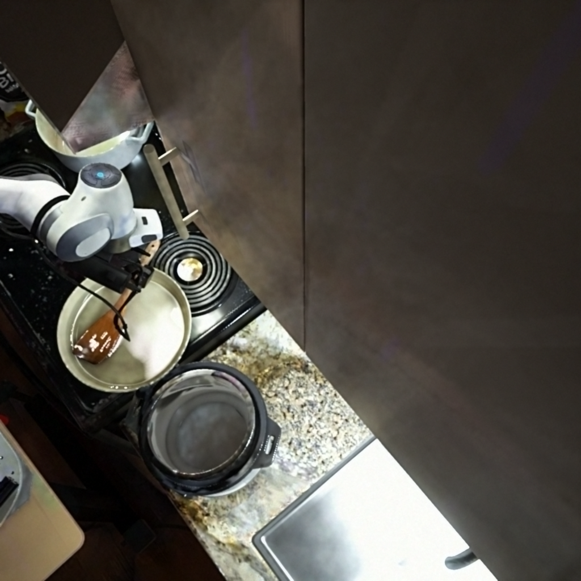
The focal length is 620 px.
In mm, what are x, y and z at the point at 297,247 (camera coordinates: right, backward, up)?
(6, -529, 37)

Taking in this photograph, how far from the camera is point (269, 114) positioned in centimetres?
39.1

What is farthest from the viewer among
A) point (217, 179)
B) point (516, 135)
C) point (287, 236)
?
point (217, 179)

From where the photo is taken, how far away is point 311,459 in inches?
52.55

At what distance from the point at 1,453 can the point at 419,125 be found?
1.249m

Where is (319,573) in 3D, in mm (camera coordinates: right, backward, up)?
(64, -1378, -630)

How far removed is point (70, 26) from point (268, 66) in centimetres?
34.9

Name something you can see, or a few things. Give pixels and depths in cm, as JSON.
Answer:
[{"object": "wooden utensil", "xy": [90, 358], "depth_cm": 134.3}]

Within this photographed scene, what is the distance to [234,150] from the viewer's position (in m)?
0.505

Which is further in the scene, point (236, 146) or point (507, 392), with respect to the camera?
point (236, 146)

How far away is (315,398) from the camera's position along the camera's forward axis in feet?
4.537

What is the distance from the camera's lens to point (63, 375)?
136.1 cm

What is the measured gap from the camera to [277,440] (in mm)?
1167

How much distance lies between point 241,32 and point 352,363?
37.0cm

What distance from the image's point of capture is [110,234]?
43.61 inches

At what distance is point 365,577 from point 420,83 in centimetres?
134.6

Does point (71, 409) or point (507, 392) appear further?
point (71, 409)

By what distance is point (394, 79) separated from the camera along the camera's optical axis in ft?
0.832
